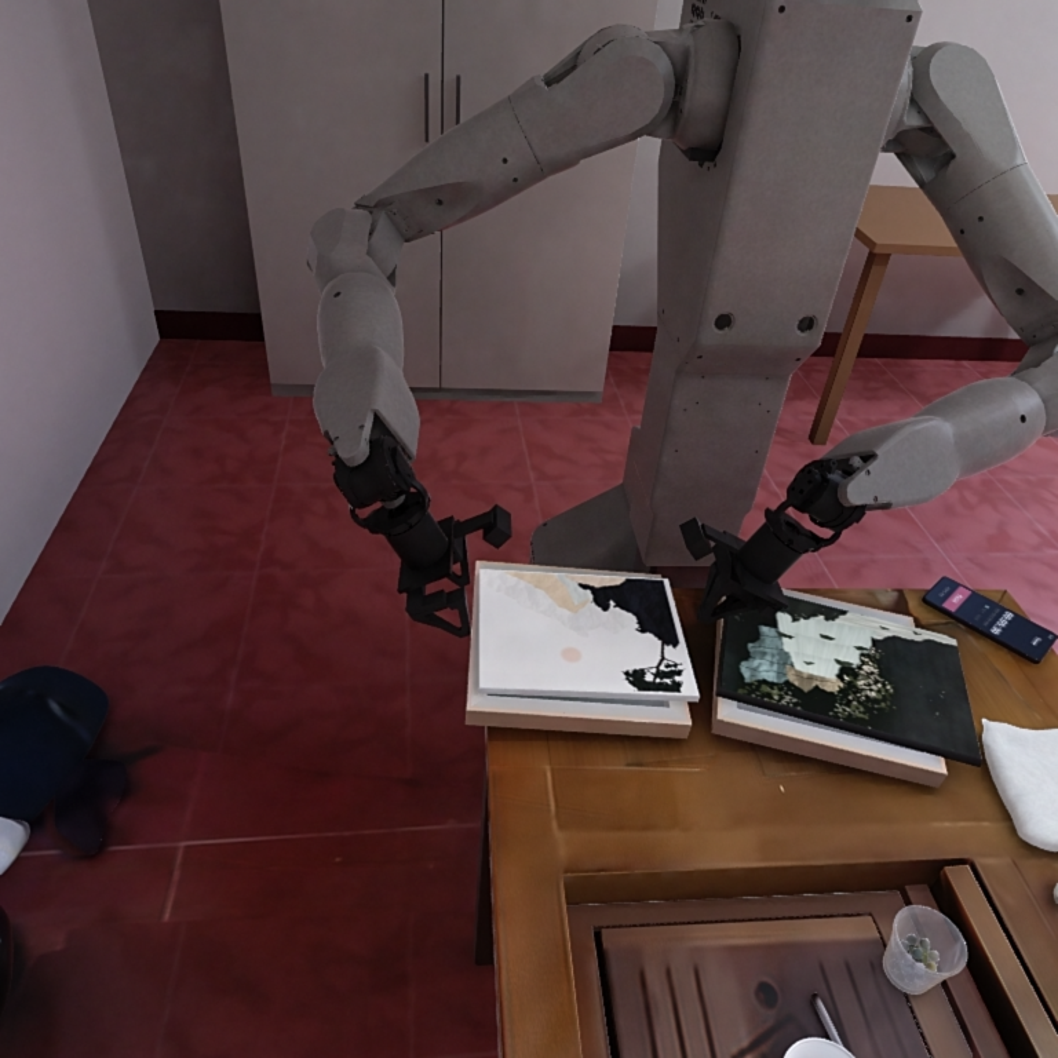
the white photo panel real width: 10.1 inches
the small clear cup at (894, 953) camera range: 30.7 inches
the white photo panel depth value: 41.0 inches
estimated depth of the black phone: 44.1 inches
